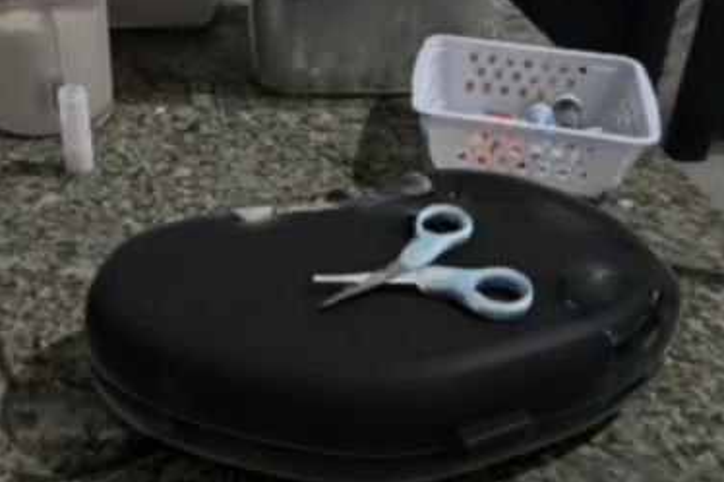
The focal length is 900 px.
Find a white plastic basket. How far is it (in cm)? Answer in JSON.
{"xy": [601, 93], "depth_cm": 63.9}
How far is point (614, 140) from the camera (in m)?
0.538
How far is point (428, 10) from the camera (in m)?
0.657
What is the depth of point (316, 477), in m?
0.375
